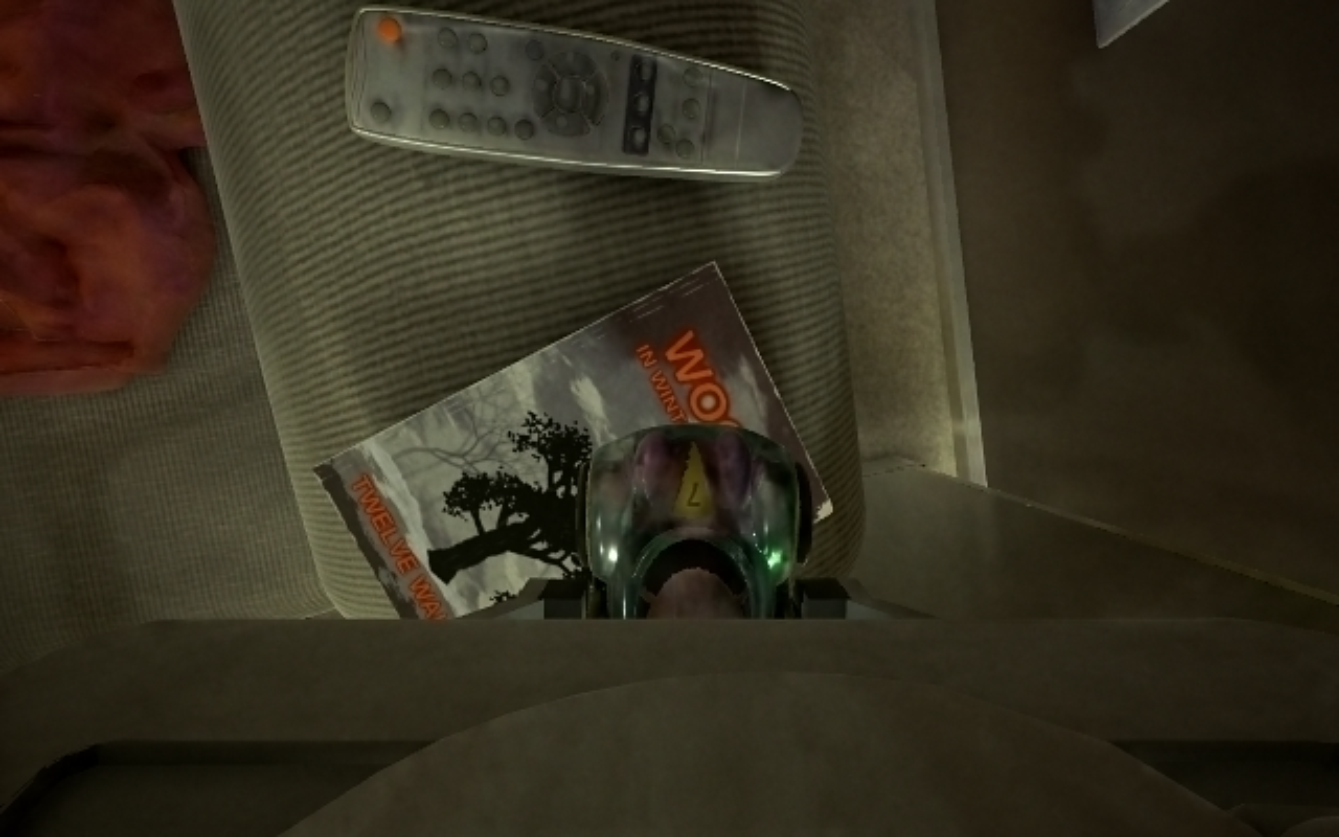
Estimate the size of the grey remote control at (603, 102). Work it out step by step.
Actual span: about 16.8 cm
Endpoints: (345, 70), (802, 127)
Apparent span = sqrt((802 - 345)^2 + (127 - 70)^2) = 461 px
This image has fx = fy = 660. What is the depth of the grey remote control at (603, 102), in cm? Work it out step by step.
Depth = focal length * actual span / apparent span = 660 * 16.8 / 461 = 24.1 cm
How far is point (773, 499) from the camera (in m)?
0.159
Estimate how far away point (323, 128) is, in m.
0.273
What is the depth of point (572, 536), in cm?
25.5
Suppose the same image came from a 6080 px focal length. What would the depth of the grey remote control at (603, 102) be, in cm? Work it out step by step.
Depth = focal length * actual span / apparent span = 6080 * 16.8 / 461 = 221.6 cm
